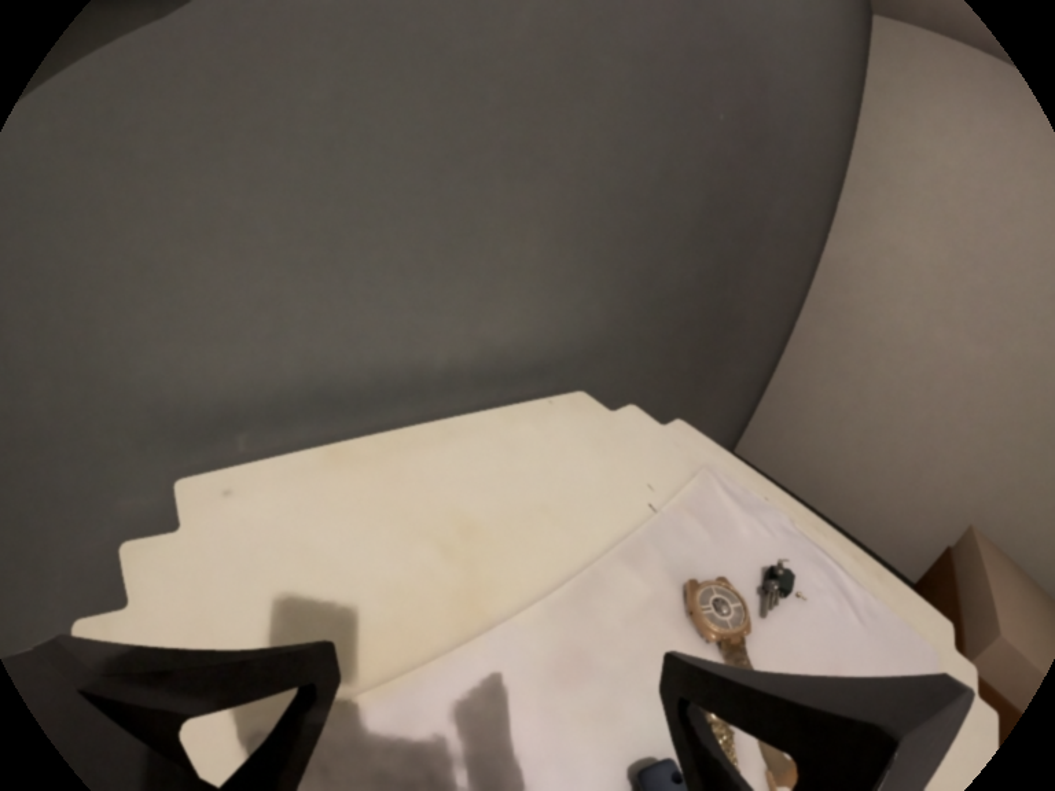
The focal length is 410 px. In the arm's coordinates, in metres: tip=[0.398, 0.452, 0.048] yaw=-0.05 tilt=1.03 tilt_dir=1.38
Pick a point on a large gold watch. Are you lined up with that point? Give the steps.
Large gold watch: at (723, 611)
Spot straight below the gripper: (452, 755)
Gap right in the picture ≈ 0.193 m
Gap up in the picture ≈ 0.105 m
Picture right, in the arm's axes = (cos(yaw), sin(yaw)) = (cos(-0.05), sin(-0.05)) = (0.999, -0.050)
Picture up, in the arm's axes = (-sin(yaw), cos(yaw)) = (0.050, 0.999)
Move = gap right * picture right + gap up * picture up = 0.193 * (0.999, -0.050) + 0.105 * (0.050, 0.999) = (0.198, 0.095) m
New position = tip + move = (0.398, 0.452) + (0.198, 0.095) = (0.596, 0.547) m
Length of the move = sqrt(0.198^2 + 0.095^2) = 0.220 m
Lined up (within 0.02 m)? 0.220 >= 0.02, so no
